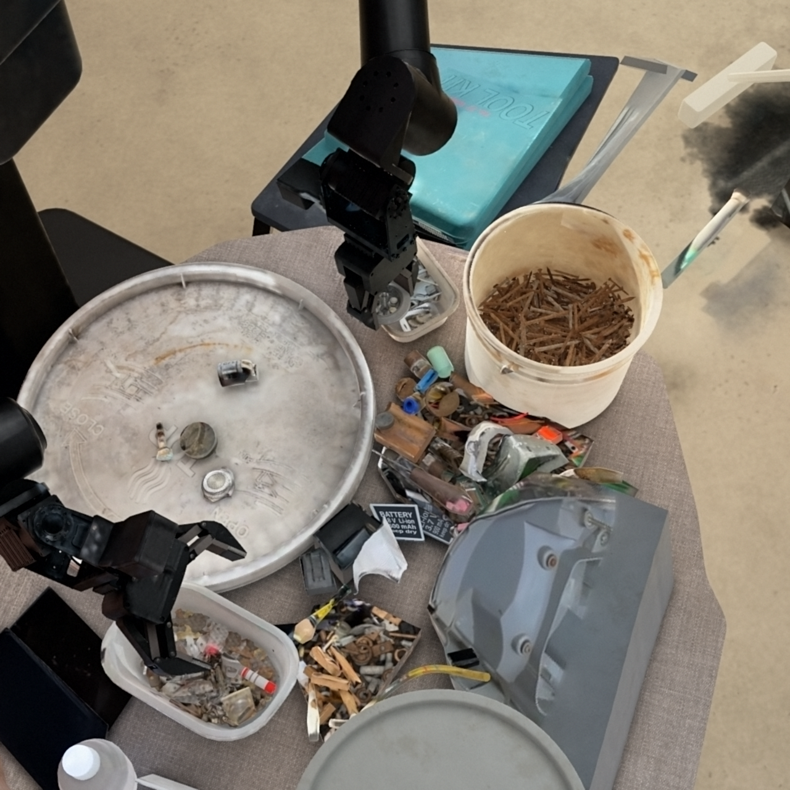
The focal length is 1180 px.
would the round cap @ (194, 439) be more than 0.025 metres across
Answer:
yes
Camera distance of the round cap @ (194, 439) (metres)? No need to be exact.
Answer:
1.4 metres
